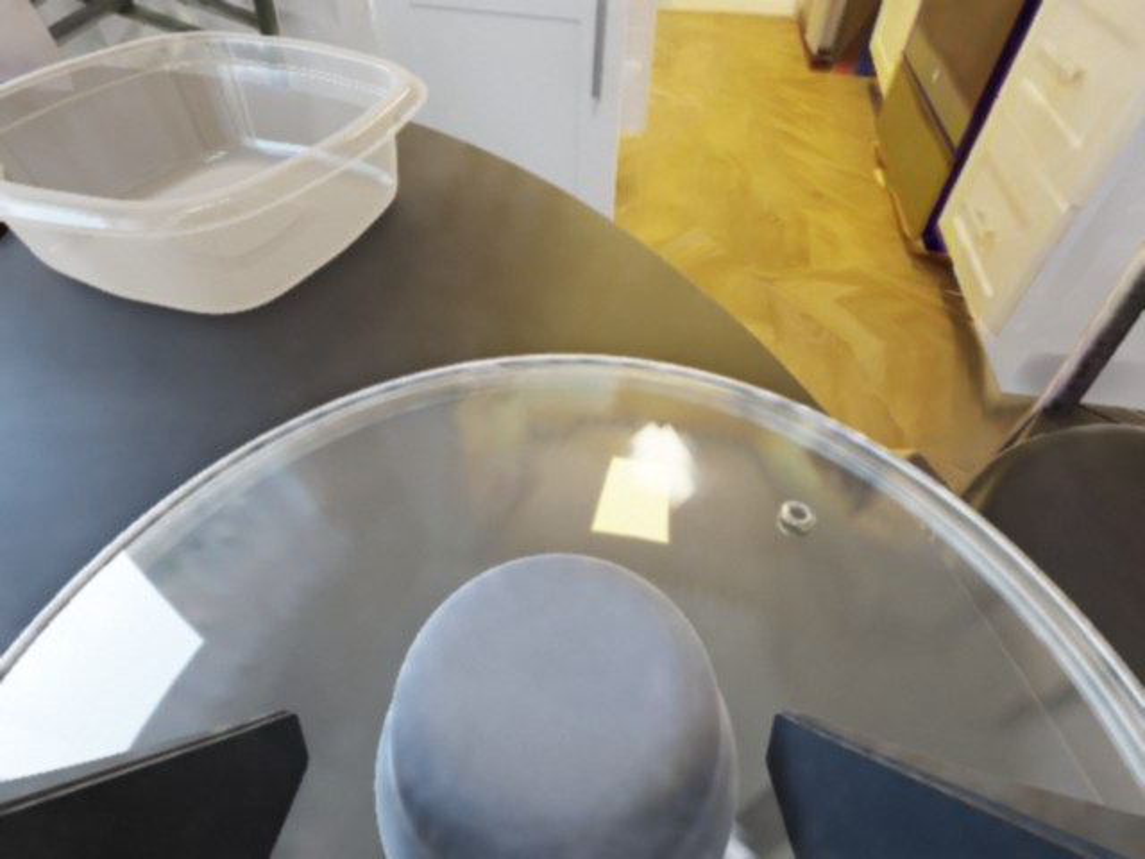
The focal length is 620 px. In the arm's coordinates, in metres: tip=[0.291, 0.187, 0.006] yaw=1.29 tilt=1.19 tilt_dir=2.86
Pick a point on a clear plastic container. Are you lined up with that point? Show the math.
Clear plastic container: pixel (185, 187)
Going straight down, the gripper lands at: (541, 768)
Error right in the picture ~ -0.199 m
Error up in the picture ~ 0.281 m
Picture right, in the arm's axes = (cos(yaw), sin(yaw)) = (cos(1.29), sin(1.29)) = (0.277, 0.961)
Picture up, in the arm's axes = (-sin(yaw), cos(yaw)) = (-0.961, 0.277)
Move = error right * picture right + error up * picture up = -0.199 * (0.277, 0.961) + 0.281 * (-0.961, 0.277) = (-0.325, -0.113) m
Goal = tip + move = (0.291, 0.187) + (-0.325, -0.113) = (-0.034, 0.074) m
Length of the move = sqrt((-0.325)**2 + (-0.113)**2) = 0.344 m
Lined up (within 0.02 m)? 0.344 >= 0.02, so no
